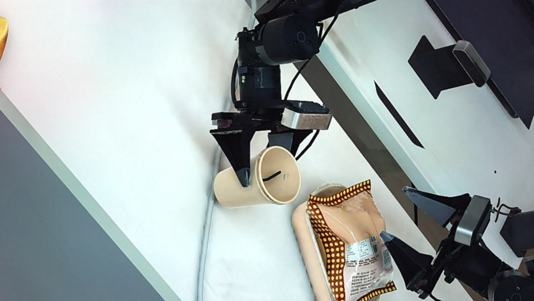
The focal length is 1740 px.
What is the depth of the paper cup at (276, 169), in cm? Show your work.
Real size ≈ 7.7 cm
Opposite edges: (269, 147), (288, 203)
Size in pixels = √((288 − 269)² + (203 − 147)²) = 59 px
Distance from the camera = focal length × real size ÷ size in pixels = 1740 × 7.7 ÷ 59 = 227.1 cm
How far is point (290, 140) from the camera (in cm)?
231.7
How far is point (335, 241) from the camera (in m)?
2.420
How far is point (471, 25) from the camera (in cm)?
279.6
